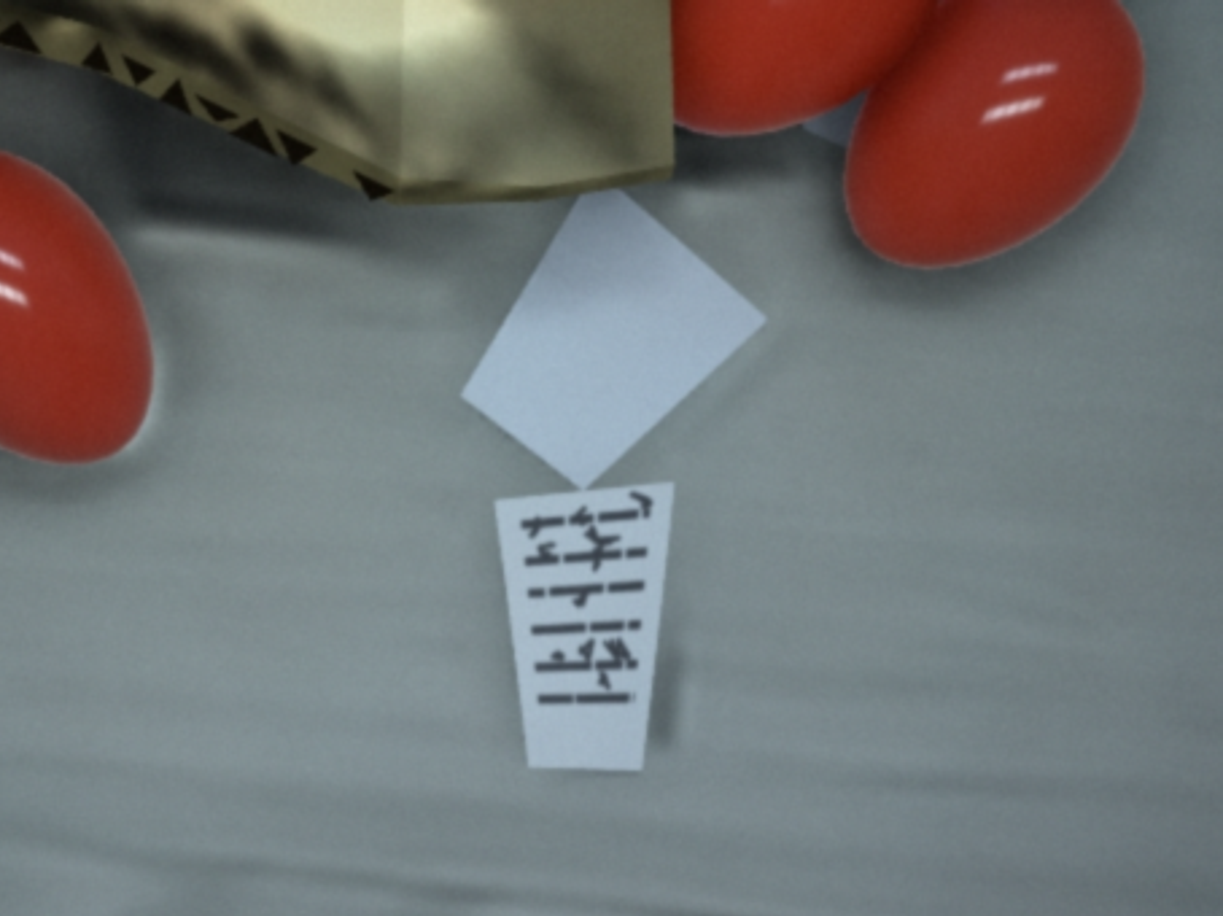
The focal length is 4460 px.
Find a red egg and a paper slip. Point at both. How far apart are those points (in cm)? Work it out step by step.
Red egg: at (28, 313), depth ≈ 49.4 cm
Paper slip: at (602, 289), depth ≈ 52.6 cm
Gap across the image ≈ 6.5 cm
Depth gap = 52.6 − 49.4 = 3.2 cm
Total distance = √(gap across the image² + depth gap²) = √(6.5² + 3.2²) = 7.2 cm
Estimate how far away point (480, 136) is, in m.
0.494
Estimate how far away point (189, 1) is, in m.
0.488
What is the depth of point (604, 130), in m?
0.497
